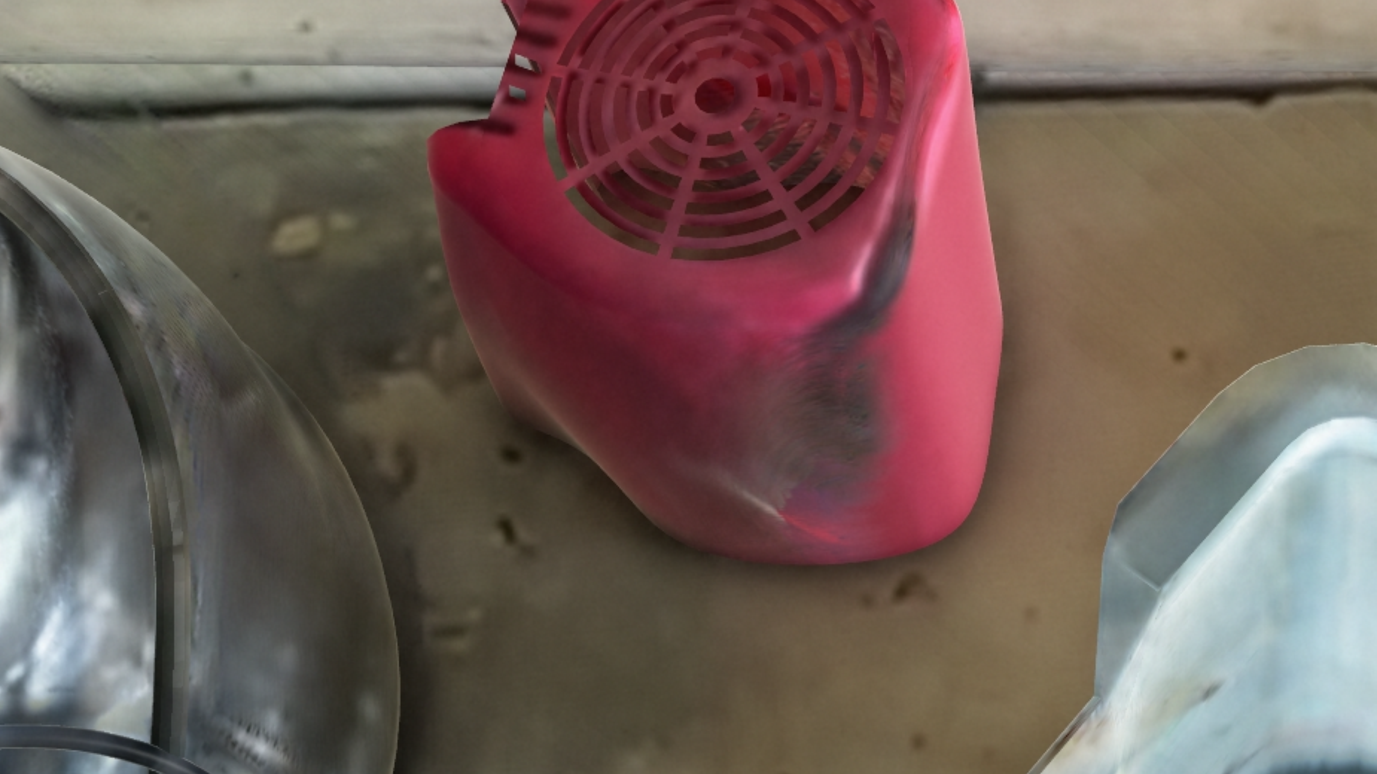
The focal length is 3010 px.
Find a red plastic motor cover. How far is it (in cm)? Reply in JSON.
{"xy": [694, 78], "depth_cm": 53.2}
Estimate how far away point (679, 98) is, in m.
0.530
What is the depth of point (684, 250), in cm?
63.8
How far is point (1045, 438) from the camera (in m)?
0.600
